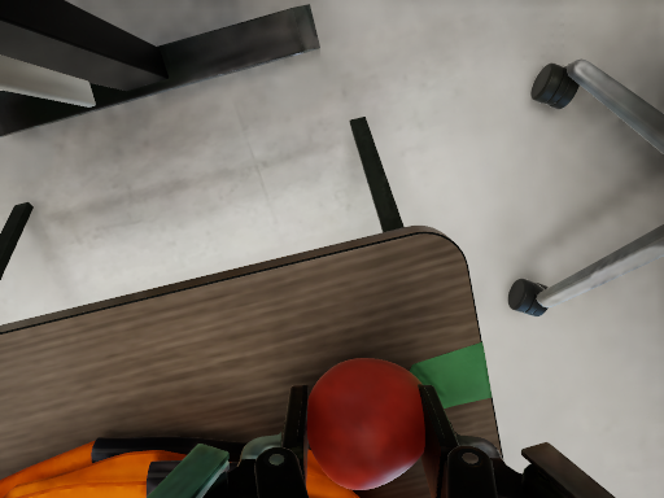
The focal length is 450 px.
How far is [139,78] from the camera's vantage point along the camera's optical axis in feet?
2.329

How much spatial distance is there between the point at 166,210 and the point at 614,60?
0.853m

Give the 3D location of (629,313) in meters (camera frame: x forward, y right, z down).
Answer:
(0.899, 0.593, 0.128)

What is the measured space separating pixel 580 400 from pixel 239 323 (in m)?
0.993

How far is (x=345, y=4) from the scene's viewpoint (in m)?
0.769

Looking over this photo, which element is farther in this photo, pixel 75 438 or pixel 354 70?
pixel 354 70

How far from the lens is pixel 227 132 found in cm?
82.9

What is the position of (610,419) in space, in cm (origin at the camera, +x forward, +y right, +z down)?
(95.6, 58.9, 36.1)

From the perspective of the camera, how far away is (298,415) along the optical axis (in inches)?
5.80

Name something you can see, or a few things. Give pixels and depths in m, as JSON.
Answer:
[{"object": "red tomato", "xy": [365, 427], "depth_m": 0.143}, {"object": "grey office chair", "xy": [557, 95], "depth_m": 0.745}]

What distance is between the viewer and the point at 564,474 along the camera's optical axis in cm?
11.3

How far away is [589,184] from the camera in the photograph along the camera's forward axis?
2.751ft

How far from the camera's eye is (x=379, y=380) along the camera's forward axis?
0.514 ft

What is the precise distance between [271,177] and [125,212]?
29.5 centimetres

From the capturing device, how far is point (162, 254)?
0.891 meters

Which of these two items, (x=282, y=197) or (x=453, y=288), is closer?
(x=453, y=288)

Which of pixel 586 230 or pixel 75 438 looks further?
pixel 586 230

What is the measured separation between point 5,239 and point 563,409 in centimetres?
113.2
